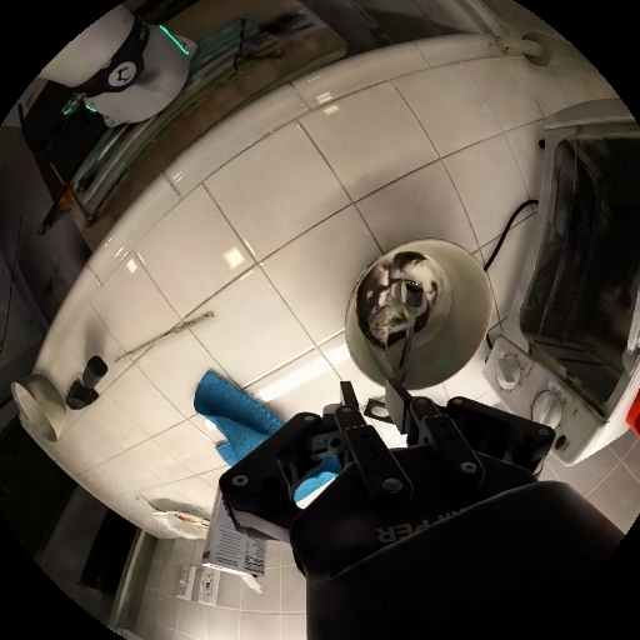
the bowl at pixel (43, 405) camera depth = 238 millimetres
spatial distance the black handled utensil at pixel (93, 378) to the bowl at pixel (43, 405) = 202 millimetres
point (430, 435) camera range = 85 millimetres
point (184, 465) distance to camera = 365 millimetres
